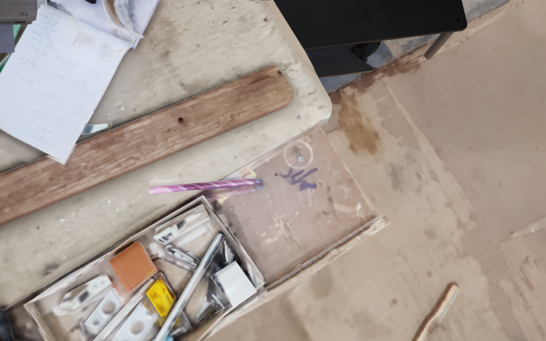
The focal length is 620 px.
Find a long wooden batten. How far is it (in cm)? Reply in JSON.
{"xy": [106, 156], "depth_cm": 65.6}
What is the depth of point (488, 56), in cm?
162.4
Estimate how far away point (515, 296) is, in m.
1.502
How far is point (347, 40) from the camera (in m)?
1.243
